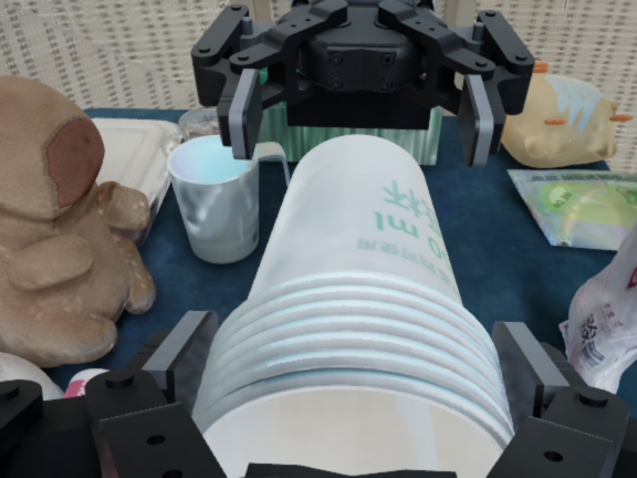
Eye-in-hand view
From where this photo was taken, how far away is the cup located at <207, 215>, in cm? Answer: That's 51.7 cm.
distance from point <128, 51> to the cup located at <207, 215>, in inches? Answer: Best guess: 20.6 in.
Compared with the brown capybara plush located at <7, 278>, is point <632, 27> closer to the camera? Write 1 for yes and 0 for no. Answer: 0
